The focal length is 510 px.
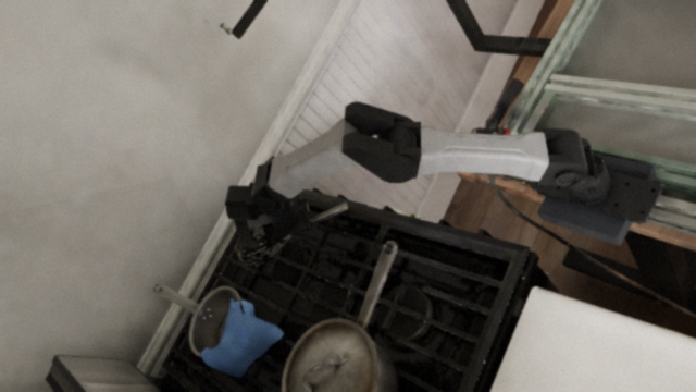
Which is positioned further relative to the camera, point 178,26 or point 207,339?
point 178,26

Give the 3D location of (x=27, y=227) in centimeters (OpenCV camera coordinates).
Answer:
(-68.5, 6.6, 108.5)

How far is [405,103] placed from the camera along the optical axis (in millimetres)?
1858

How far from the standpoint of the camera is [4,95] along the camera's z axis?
1014mm

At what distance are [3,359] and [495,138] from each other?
43.93 inches

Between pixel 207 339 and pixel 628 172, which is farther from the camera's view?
pixel 207 339

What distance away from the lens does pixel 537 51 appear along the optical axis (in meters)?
1.204

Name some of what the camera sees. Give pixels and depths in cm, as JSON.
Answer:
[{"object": "pot", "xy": [377, 276], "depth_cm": 87.1}, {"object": "blue cloth", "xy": [245, 350], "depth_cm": 104.0}]

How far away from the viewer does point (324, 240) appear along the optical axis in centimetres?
114.0

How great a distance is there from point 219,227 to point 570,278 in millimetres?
1174

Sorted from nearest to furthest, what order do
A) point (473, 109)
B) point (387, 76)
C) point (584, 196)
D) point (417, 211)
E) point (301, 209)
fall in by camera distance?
1. point (584, 196)
2. point (301, 209)
3. point (387, 76)
4. point (417, 211)
5. point (473, 109)

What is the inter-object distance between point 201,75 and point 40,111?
38.0 cm

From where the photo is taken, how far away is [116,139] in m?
1.180

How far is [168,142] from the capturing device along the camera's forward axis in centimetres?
126.7

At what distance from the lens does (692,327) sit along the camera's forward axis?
57.73 inches

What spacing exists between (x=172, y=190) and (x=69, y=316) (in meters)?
0.375

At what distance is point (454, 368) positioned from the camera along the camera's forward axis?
2.841 feet

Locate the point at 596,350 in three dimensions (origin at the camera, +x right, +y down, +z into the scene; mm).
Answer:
(369, 229, 754)
